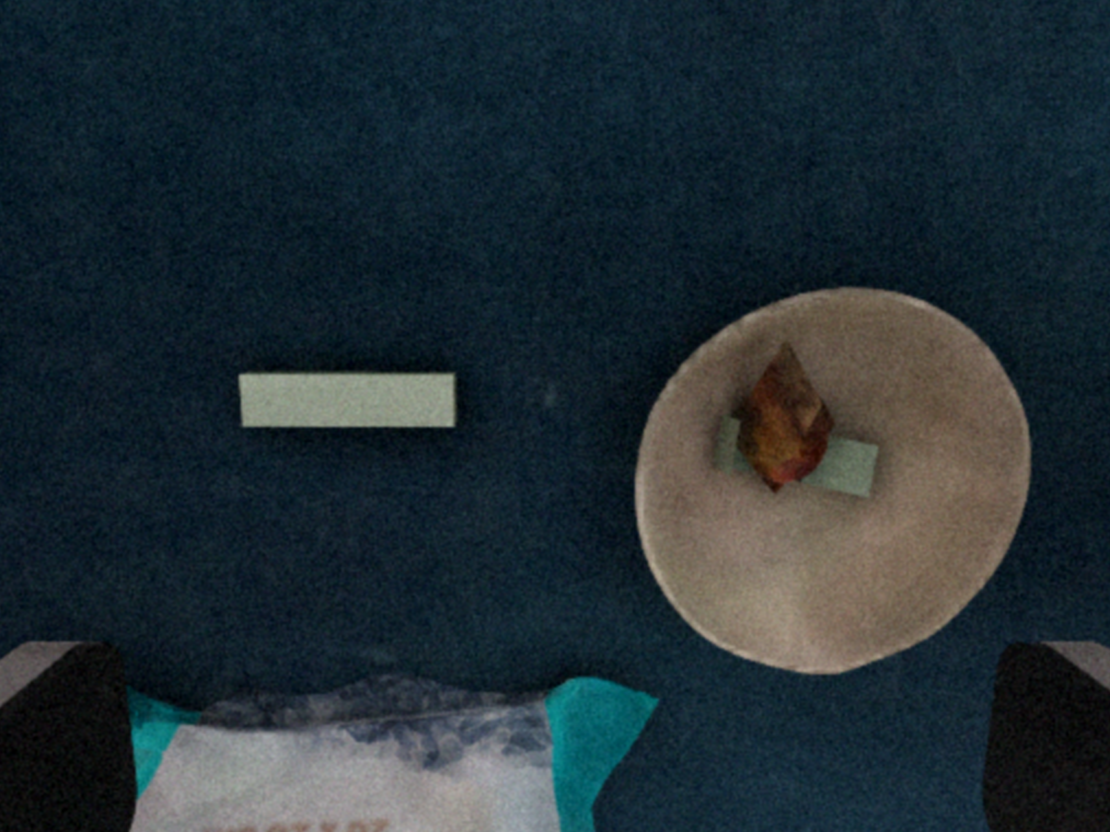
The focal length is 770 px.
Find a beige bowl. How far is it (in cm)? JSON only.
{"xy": [859, 559], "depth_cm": 26.5}
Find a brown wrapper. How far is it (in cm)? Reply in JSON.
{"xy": [789, 432], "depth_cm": 25.4}
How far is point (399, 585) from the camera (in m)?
0.298
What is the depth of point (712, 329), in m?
0.279
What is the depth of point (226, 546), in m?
0.295
